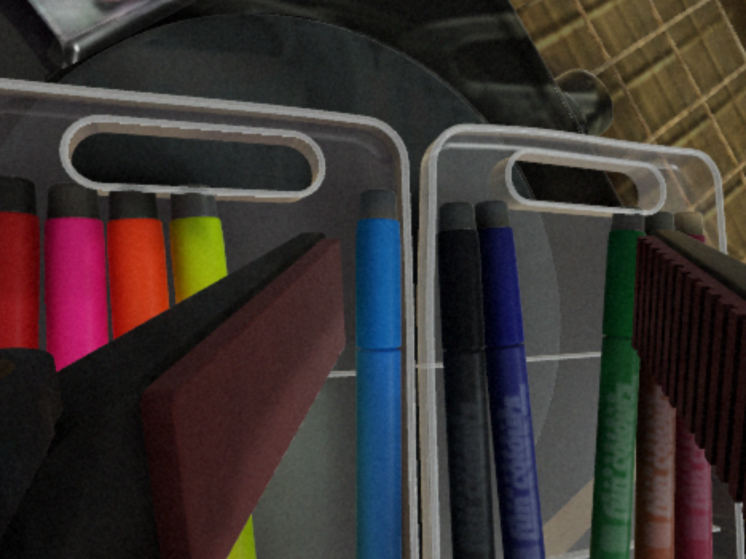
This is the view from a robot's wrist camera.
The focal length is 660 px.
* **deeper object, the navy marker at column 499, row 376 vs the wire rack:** wire rack
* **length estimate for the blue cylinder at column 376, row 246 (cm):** 4
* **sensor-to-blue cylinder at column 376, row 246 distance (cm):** 17
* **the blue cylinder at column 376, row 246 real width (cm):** 1
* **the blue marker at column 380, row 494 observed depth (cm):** 16
